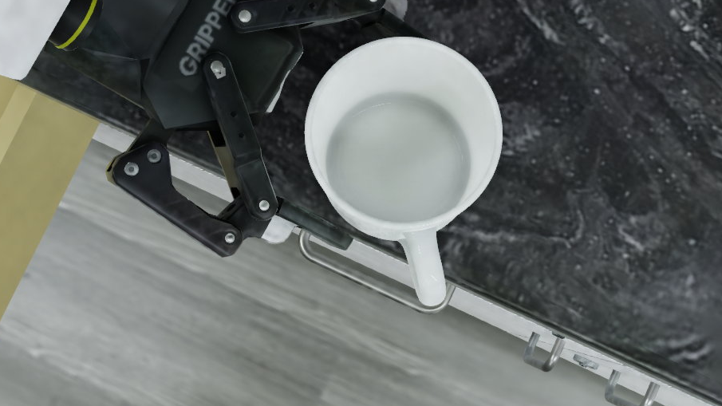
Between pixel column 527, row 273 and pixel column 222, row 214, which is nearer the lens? Pixel column 222, row 214.
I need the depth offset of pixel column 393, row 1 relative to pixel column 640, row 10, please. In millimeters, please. -64 millimetres.
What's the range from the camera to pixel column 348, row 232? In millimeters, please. 409 millimetres.
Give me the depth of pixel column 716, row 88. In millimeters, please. 407 millimetres.
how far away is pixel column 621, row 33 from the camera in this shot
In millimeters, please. 411 millimetres.
